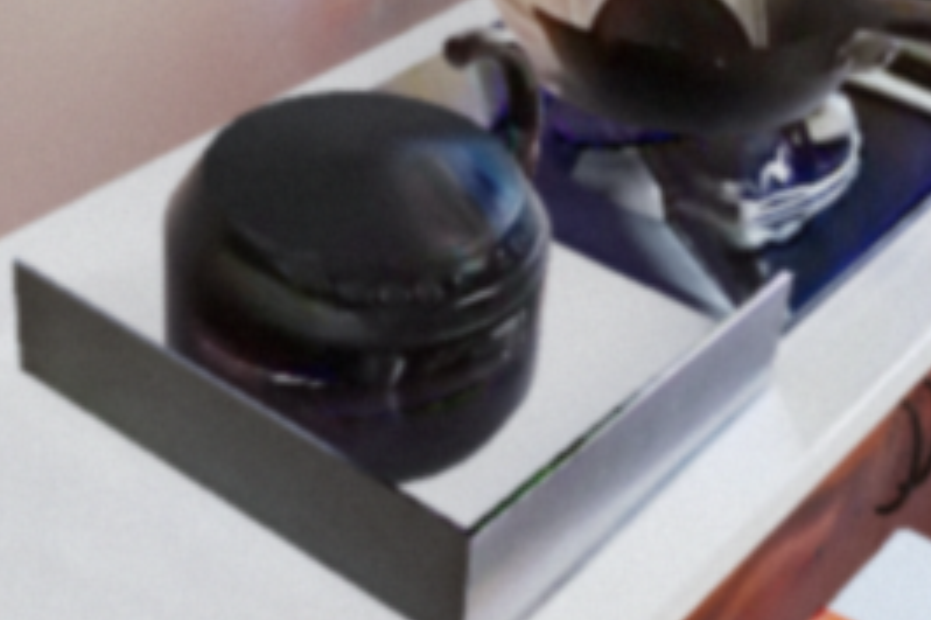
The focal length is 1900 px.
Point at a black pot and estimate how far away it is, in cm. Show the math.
Location: (390, 310)
Edge pixels: (164, 264), (549, 252)
Size in pixels = √((549 − 164)² + (264 − 252)²) = 385 px
True size ≈ 23.9 cm
Depth = focal length × true size / size in pixels = 1900 × 23.9 / 385 = 117.9 cm
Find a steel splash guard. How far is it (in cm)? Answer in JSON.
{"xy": [302, 492], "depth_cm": 112.2}
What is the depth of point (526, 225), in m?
1.19
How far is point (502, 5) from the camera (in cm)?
144.8
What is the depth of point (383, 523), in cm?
108.3
